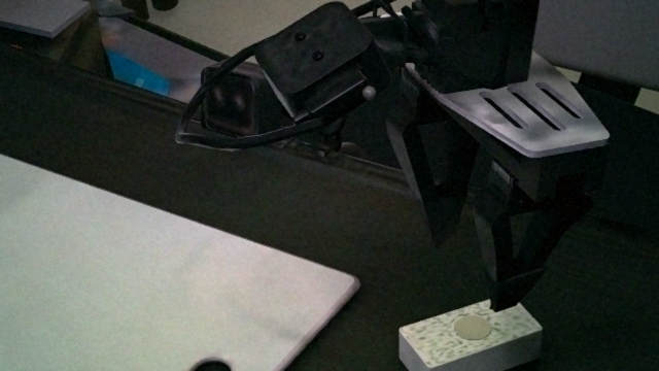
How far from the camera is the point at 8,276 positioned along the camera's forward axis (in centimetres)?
83.5

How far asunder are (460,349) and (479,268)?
0.101 metres

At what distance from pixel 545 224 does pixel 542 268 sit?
27mm

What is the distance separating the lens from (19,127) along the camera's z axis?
0.989 m

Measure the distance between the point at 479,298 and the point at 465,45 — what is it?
0.760 ft

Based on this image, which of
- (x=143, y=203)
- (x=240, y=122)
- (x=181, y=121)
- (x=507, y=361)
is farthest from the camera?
(x=240, y=122)

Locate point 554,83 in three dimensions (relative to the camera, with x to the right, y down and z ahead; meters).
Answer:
(0.104, -0.047, 0.648)

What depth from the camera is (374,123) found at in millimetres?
1391

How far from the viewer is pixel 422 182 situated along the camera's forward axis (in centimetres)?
71.7

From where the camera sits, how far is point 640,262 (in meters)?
0.832

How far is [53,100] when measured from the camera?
1017mm

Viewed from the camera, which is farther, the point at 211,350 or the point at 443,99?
the point at 211,350

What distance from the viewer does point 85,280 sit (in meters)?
0.830

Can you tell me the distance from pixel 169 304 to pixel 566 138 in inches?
11.72

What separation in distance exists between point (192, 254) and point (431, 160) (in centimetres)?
52.1

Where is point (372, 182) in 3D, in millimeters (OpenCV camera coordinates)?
(28, -2, 911)

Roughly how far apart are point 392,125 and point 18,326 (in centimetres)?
25.4

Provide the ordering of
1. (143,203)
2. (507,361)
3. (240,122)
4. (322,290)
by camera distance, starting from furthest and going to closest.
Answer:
(240,122)
(143,203)
(322,290)
(507,361)

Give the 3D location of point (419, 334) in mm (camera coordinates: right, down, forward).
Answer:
(49, 81, 757)

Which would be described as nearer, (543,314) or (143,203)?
(543,314)

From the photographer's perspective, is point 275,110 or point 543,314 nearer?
point 543,314

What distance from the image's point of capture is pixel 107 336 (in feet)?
2.582

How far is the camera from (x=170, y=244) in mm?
856
